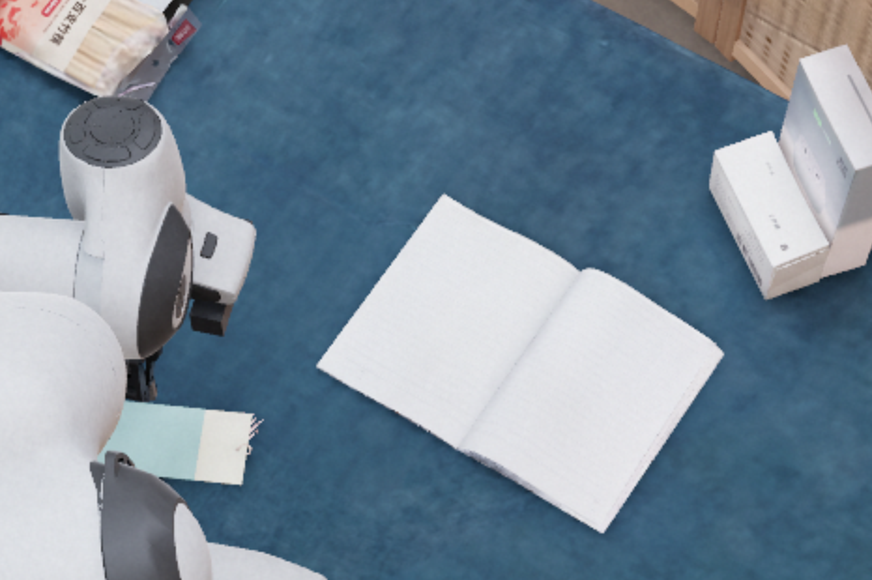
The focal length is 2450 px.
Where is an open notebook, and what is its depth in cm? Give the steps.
Location: (431, 345)
Edge pixels: (383, 274), (666, 439)
Size in the image = √((666 - 383)² + (439 - 274)²) = 328 px
Physical size ≈ 29.7 cm
Depth = focal length · physical size / size in the image = 2450 · 29.7 / 328 = 221.8 cm
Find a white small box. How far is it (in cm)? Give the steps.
Location: (755, 180)
Edge pixels: (734, 144), (803, 285)
Size in the image = √((803 - 734)² + (285 - 144)²) = 157 px
Physical size ≈ 14.2 cm
Depth = focal length · physical size / size in the image = 2450 · 14.2 / 157 = 221.6 cm
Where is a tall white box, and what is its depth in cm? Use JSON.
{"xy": [831, 103], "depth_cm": 208.0}
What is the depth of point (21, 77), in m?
2.311
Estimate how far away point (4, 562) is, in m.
1.349
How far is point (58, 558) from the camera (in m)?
1.346
